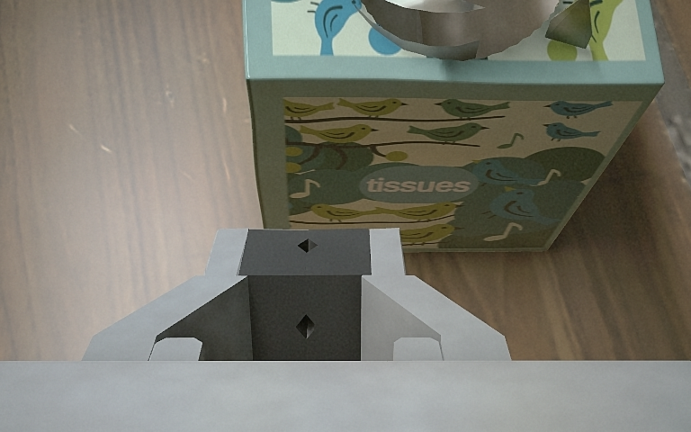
Which of the two, point column 369, row 284 or point column 293, row 368, is further from the camera?
Point column 369, row 284

Which of the two, point column 677, row 334 or point column 52, row 391, is further from the camera?
Point column 677, row 334

Which of the two, point column 608, row 213 or point column 347, row 270, is further from the camera?
Point column 608, row 213

Point column 575, row 217 is less than 30 in from camera, true? (yes/no)
Yes

